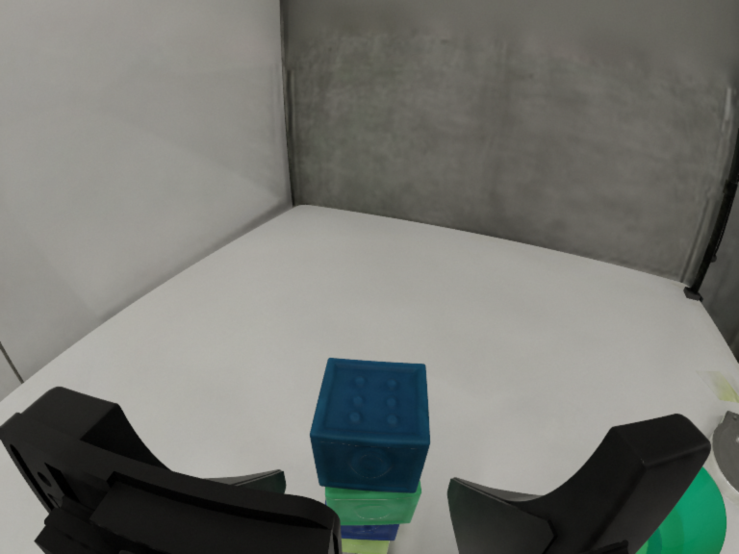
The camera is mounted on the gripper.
est. distance the green block at pixel 377,505 to the point at 573,163 (cm) = 84.7
depth to the point at 6,258 (cm) = 33.2
closer to camera (the green block at pixel 377,505 vs the point at 21,158) = green block at pixel 377,505
